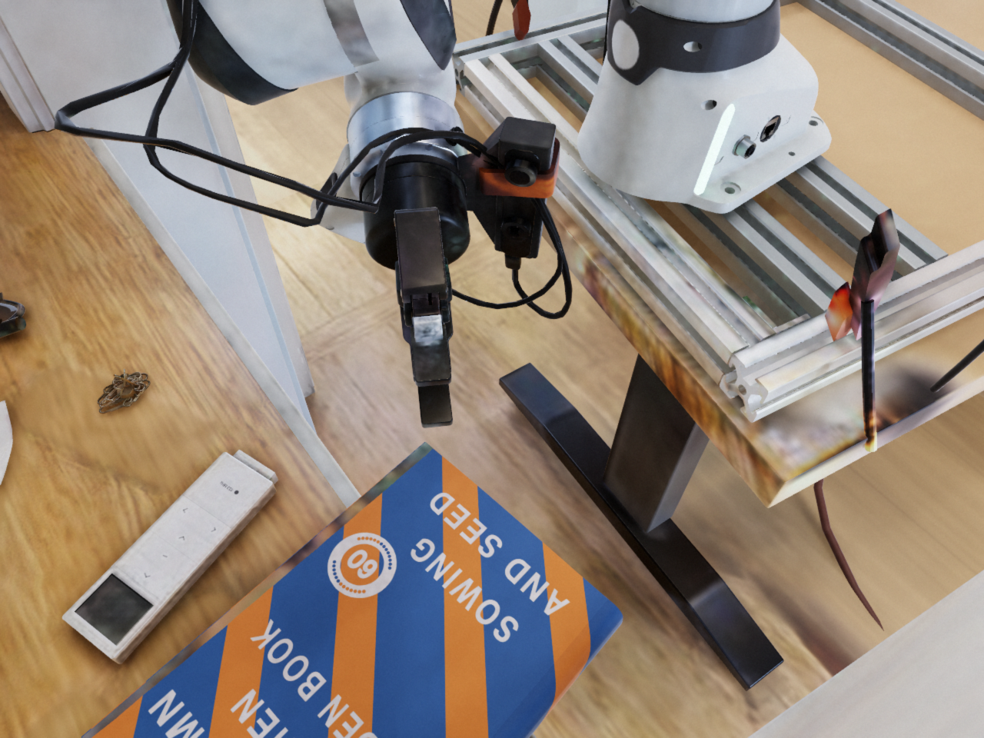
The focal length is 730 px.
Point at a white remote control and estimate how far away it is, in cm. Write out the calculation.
Position in the image: (115, 621)
Edge pixels: (149, 527), (201, 575)
Size in the image = √((201 - 149)² + (575 - 527)²) = 71 px
Actual size ≈ 4.4 cm
Distance from the camera = focal length · actual size / size in the image = 730 · 4.4 / 71 = 45.2 cm
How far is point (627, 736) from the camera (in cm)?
105.9
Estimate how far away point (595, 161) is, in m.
0.610
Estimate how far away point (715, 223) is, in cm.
61.8
